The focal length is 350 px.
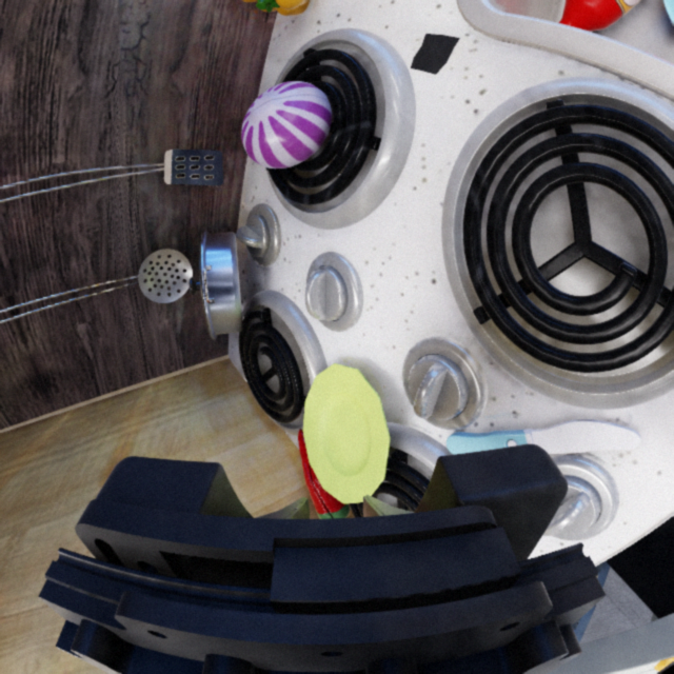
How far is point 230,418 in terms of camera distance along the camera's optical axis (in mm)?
348

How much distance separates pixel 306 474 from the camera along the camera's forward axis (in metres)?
0.275

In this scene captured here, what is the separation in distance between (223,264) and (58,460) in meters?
0.252

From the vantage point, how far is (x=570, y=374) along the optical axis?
0.126 meters

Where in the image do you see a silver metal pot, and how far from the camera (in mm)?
(218, 291), 248 mm

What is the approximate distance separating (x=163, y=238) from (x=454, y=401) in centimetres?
26.6

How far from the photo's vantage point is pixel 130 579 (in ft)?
0.113

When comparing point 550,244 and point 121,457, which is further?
point 121,457

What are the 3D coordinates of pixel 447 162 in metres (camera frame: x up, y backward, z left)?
(0.085, -0.149, -0.053)

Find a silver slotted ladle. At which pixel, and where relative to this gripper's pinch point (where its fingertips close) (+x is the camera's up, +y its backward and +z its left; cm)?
[141,275], offset (13.0, -11.1, 16.5)

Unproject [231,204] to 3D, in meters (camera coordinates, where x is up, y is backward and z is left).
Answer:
(0.123, -0.299, 0.099)

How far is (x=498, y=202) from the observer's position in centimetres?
11.8

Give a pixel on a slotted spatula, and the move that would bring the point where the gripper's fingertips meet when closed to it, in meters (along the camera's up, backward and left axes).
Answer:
(167, 169), offset (0.206, -0.074, 0.129)

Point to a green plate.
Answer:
(343,420)

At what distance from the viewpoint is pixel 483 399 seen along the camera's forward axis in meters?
0.164

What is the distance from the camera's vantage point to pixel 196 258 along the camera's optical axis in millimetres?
309

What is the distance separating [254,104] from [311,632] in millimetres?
215

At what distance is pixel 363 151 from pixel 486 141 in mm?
67

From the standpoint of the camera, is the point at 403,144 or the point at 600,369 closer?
the point at 600,369

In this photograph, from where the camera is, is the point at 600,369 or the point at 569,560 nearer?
the point at 569,560

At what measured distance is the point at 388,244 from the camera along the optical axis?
0.191 meters
